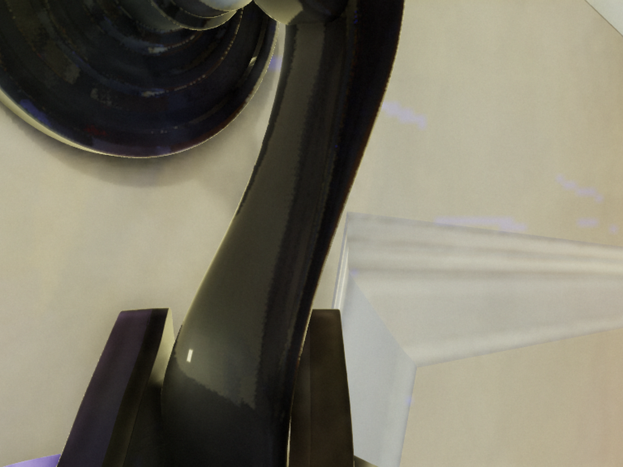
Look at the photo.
The difference in camera distance, the spot at (96, 318) minus the spot at (108, 465), is five centimetres.
From where the picture was taken, the spot at (118, 329) is about eight centimetres away.
The distance between the lens and the spot at (335, 112) is seven centimetres.
The spot at (99, 110) has a depth from the camera of ten centimetres.
The spot at (45, 232) appears at a camera distance of ten centimetres.
The camera is separated from the spot at (212, 26) by ten centimetres.
